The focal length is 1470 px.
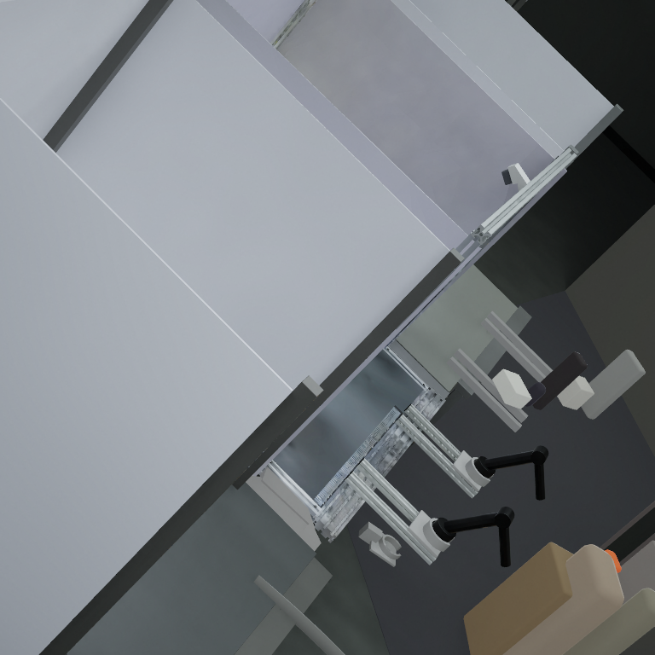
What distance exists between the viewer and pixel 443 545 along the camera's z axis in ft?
14.82

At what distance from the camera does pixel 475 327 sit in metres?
6.07

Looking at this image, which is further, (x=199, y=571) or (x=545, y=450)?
(x=545, y=450)

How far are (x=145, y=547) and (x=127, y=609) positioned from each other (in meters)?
0.57

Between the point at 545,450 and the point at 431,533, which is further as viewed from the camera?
the point at 545,450

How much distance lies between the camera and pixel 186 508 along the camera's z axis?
2891mm

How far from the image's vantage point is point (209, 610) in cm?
365.8

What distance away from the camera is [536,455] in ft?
16.18

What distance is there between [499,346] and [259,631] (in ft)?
8.61

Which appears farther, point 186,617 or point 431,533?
point 431,533

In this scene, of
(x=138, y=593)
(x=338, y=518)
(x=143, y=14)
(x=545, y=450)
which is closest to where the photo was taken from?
(x=138, y=593)

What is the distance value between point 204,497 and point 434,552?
5.798ft

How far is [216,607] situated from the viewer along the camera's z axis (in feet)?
12.08

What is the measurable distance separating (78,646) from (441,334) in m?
2.80

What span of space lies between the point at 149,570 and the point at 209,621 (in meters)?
0.19

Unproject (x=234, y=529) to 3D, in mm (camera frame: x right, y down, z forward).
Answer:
(-253, 546, 3966)

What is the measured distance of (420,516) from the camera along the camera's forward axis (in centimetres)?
460.2

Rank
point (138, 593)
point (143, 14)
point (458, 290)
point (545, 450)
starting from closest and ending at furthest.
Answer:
1. point (138, 593)
2. point (143, 14)
3. point (545, 450)
4. point (458, 290)

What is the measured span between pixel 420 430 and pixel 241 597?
147.1cm

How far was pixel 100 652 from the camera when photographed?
129.90 inches

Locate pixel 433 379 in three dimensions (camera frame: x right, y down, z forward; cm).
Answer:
(39.6, 19.5, 546.3)

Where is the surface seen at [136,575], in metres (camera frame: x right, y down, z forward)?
(-0.389, 0.503, 2.975)

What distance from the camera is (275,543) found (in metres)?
4.04
